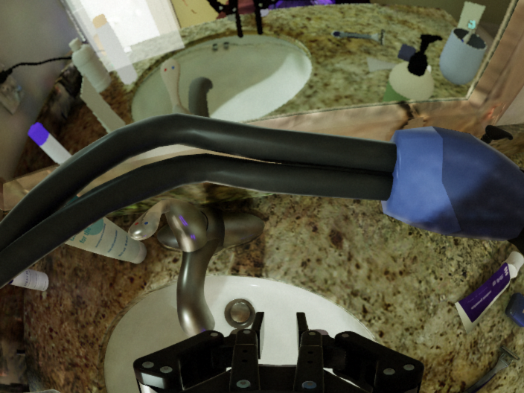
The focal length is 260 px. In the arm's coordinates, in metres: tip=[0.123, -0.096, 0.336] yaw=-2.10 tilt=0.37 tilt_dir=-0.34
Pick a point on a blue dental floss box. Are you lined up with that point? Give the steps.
Blue dental floss box: at (522, 316)
Spot straight below the gripper: (294, 313)
Error right in the picture ≈ 0.342 m
Error up in the picture ≈ -0.054 m
Picture right, in the arm's axes = (cos(yaw), sin(yaw)) = (cos(-2.10), sin(-2.10)) = (-0.505, -0.863)
Picture up, in the arm's axes = (-sin(yaw), cos(yaw)) = (0.863, -0.505)
Move = error right · picture right + error up · picture up = 0.342 · (-0.505, -0.863) + (-0.054) · (0.863, -0.505) = (-0.219, -0.268) m
New position = tip + move = (0.123, -0.096) + (-0.219, -0.268) = (-0.096, -0.364) m
Length of the move = √((-0.219)² + (-0.268)²) = 0.346 m
Lined up (within 0.02 m)? 0.346 ≥ 0.02, so no
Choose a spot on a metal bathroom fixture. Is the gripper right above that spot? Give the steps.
Metal bathroom fixture: at (186, 213)
Spot straight below the gripper: (294, 313)
Error right in the picture ≈ -0.103 m
Error up in the picture ≈ 0.103 m
Picture right, in the arm's axes = (cos(yaw), sin(yaw)) = (cos(-2.10), sin(-2.10)) = (-0.505, -0.863)
Picture up, in the arm's axes = (-sin(yaw), cos(yaw)) = (0.863, -0.505)
Move = error right · picture right + error up · picture up = -0.103 · (-0.505, -0.863) + 0.103 · (0.863, -0.505) = (0.141, 0.037) m
New position = tip + move = (0.123, -0.096) + (0.141, 0.037) = (0.264, -0.059) m
Length of the move = √(0.141² + 0.037²) = 0.146 m
Lined up (within 0.02 m)? 0.146 ≥ 0.02, so no
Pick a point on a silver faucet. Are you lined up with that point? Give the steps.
Silver faucet: at (196, 304)
Spot straight below the gripper: (294, 313)
Error right in the picture ≈ -0.092 m
Error up in the picture ≈ 0.011 m
Picture right, in the arm's axes = (cos(yaw), sin(yaw)) = (cos(-2.10), sin(-2.10)) = (-0.505, -0.863)
Picture up, in the arm's axes = (-sin(yaw), cos(yaw)) = (0.863, -0.505)
Move = error right · picture right + error up · picture up = -0.092 · (-0.505, -0.863) + 0.011 · (0.863, -0.505) = (0.056, 0.074) m
New position = tip + move = (0.123, -0.096) + (0.056, 0.074) = (0.179, -0.022) m
Length of the move = √(0.056² + 0.074²) = 0.093 m
Lined up (within 0.02 m)? 0.093 ≥ 0.02, so no
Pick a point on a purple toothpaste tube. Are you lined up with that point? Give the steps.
Purple toothpaste tube: at (470, 306)
Spot straight below the gripper: (294, 313)
Error right in the picture ≈ 0.245 m
Error up in the picture ≈ -0.014 m (as if seen from straight overhead; perspective puts the point's pixel above the landing spot)
Picture right, in the arm's axes = (cos(yaw), sin(yaw)) = (cos(-2.10), sin(-2.10)) = (-0.505, -0.863)
Picture up, in the arm's axes = (-sin(yaw), cos(yaw)) = (0.863, -0.505)
Move = error right · picture right + error up · picture up = 0.245 · (-0.505, -0.863) + (-0.014) · (0.863, -0.505) = (-0.136, -0.204) m
New position = tip + move = (0.123, -0.096) + (-0.136, -0.204) = (-0.013, -0.300) m
Length of the move = √((-0.136)² + (-0.204)²) = 0.245 m
Lined up (within 0.02 m)? 0.245 ≥ 0.02, so no
